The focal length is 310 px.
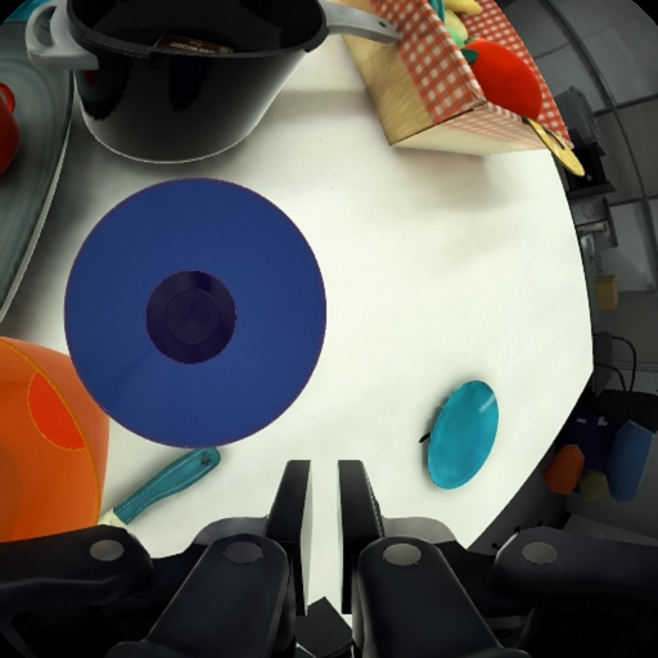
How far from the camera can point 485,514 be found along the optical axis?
0.28 m

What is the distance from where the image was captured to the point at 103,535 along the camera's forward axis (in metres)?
0.03

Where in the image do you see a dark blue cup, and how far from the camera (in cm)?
(235, 274), 13.8 cm

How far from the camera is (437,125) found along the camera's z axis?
15.0cm

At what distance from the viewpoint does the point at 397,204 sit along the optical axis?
0.21 m

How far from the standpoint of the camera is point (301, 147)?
17.3cm

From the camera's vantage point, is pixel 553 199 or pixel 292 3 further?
pixel 553 199

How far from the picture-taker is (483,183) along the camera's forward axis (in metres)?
0.26

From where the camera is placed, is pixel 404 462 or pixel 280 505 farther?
pixel 404 462

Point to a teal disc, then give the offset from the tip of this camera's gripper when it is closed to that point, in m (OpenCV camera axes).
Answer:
[453,468], offset (0.110, 0.078, 0.161)

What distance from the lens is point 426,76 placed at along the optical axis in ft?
0.44

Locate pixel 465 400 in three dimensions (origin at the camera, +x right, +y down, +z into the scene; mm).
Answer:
(116, 61, 240)

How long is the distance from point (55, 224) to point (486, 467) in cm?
39.8

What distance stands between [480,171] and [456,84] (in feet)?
0.55

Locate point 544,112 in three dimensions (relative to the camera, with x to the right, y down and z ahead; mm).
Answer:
(204, -205, 190)

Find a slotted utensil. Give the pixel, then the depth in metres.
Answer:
(161, 482), 0.130 metres

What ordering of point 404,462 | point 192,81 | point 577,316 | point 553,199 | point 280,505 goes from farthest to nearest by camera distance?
point 577,316
point 553,199
point 404,462
point 192,81
point 280,505

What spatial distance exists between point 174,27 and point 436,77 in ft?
0.54

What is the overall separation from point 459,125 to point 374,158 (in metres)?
0.07

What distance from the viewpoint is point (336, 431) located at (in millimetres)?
187
